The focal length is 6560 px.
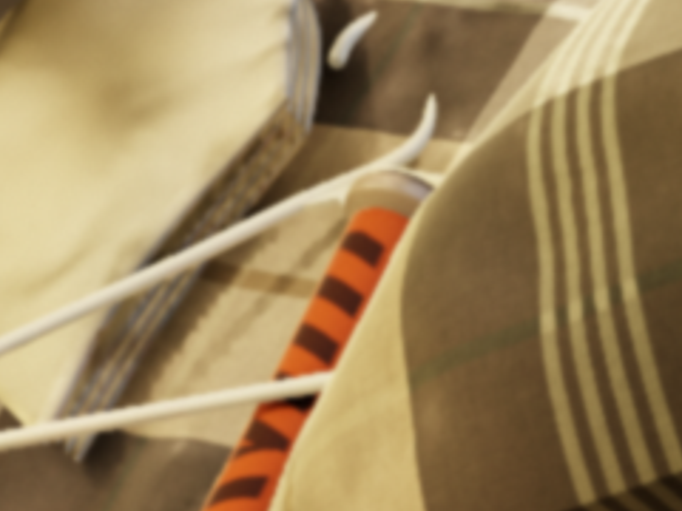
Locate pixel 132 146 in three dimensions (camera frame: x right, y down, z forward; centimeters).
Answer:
(-8.3, -4.3, 260.4)

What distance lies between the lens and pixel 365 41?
8.604 feet

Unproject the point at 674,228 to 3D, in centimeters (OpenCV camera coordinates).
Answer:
(10.4, -0.8, 204.4)

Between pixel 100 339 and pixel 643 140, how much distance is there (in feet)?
1.776

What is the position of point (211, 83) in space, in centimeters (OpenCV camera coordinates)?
(-5.1, -6.8, 259.3)

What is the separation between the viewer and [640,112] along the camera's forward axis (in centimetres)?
206.3

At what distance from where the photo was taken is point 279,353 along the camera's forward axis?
2524mm

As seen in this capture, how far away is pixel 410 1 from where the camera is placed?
261.3 centimetres

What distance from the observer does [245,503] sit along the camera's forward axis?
2.428 m

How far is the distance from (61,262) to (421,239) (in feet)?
1.598

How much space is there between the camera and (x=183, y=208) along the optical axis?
2564 mm

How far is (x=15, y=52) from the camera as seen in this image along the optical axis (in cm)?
268.4

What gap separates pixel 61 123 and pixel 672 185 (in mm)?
642

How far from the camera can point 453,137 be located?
2538mm

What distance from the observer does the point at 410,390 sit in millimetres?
2113
